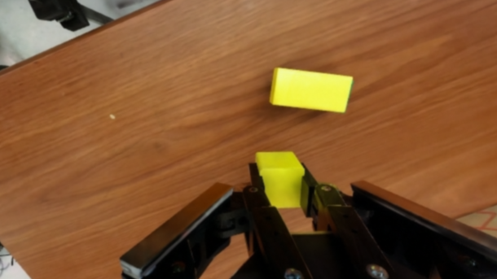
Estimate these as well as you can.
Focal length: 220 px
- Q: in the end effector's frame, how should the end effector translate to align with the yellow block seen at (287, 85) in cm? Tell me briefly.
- About 1.1 cm to the right and 6.4 cm up.
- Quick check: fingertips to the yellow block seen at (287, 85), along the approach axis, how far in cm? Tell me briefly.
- Estimated 2.3 cm.
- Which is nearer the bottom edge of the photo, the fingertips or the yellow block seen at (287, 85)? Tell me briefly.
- The fingertips are nearer the bottom of the photo than the yellow block seen at (287, 85).
